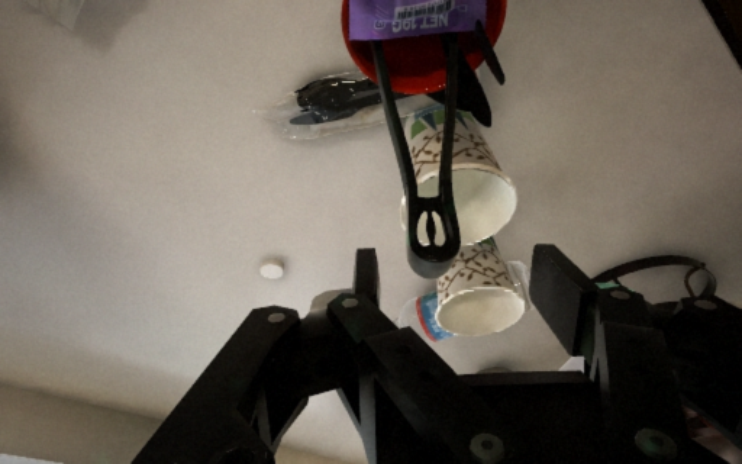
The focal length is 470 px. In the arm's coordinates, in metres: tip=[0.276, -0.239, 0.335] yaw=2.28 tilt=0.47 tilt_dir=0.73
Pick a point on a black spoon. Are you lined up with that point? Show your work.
Black spoon: at (483, 115)
Going straight down, the gripper lands at: (399, 1)
Error right in the picture ~ 0.035 m
Error up in the picture ~ -0.009 m
Picture right, in the arm's axes = (cos(yaw), sin(yaw)) = (cos(2.28), sin(2.28)) = (-0.651, 0.759)
Picture up, in the arm's axes = (-sin(yaw), cos(yaw)) = (-0.759, -0.651)
Move = error right * picture right + error up * picture up = 0.035 * (-0.651, 0.759) + (-0.009) * (-0.759, -0.651) = (-0.016, 0.032) m
Goal = tip + move = (0.276, -0.239) + (-0.016, 0.032) = (0.260, -0.207) m
Length of the move = sqrt((-0.016)**2 + 0.032**2) = 0.036 m
Lined up (within 0.02 m)? 0.036 >= 0.02, so no
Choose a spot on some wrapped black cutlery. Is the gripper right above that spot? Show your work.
Wrapped black cutlery: at (316, 100)
Going straight down, the gripper lands at: (399, 1)
Error right in the picture ~ -0.067 m
Error up in the picture ~ -0.075 m
Picture right, in the arm's axes = (cos(yaw), sin(yaw)) = (cos(2.28), sin(2.28)) = (-0.651, 0.759)
Picture up, in the arm's axes = (-sin(yaw), cos(yaw)) = (-0.759, -0.651)
Move = error right * picture right + error up * picture up = -0.067 * (-0.651, 0.759) + (-0.075) * (-0.759, -0.651) = (0.101, -0.002) m
Goal = tip + move = (0.276, -0.239) + (0.101, -0.002) = (0.377, -0.241) m
Length of the move = sqrt(0.101**2 + (-0.002)**2) = 0.101 m
Lined up (within 0.02 m)? 0.101 >= 0.02, so no
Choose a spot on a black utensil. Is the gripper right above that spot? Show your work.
Black utensil: at (478, 32)
Going straight down, the gripper lands at: (399, 1)
Error right in the picture ~ 0.034 m
Error up in the picture ~ 0.024 m, after correcting for the viewing angle (in raw pixels, the point is below the landing spot)
Picture right, in the arm's axes = (cos(yaw), sin(yaw)) = (cos(2.28), sin(2.28)) = (-0.651, 0.759)
Picture up, in the arm's axes = (-sin(yaw), cos(yaw)) = (-0.759, -0.651)
Move = error right * picture right + error up * picture up = 0.034 * (-0.651, 0.759) + 0.024 * (-0.759, -0.651) = (-0.040, 0.010) m
Goal = tip + move = (0.276, -0.239) + (-0.040, 0.010) = (0.236, -0.229) m
Length of the move = sqrt((-0.040)**2 + 0.010**2) = 0.041 m
Lined up (within 0.02 m)? 0.041 >= 0.02, so no
